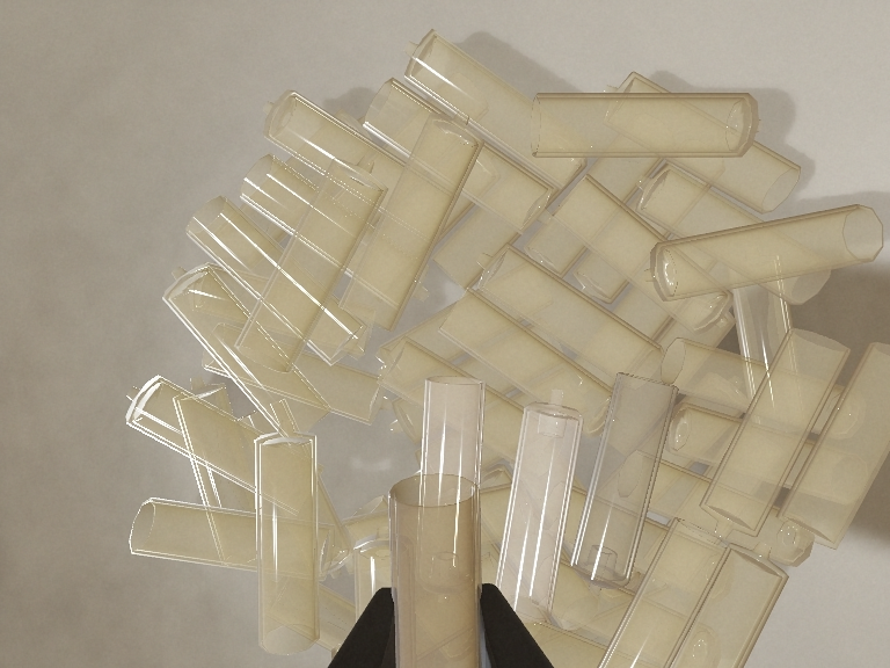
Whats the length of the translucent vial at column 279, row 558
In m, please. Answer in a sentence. That's around 0.054 meters.
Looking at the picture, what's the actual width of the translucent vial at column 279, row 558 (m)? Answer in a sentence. My estimate is 0.014 meters.
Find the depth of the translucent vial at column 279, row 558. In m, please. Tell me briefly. Looks like 0.138 meters.
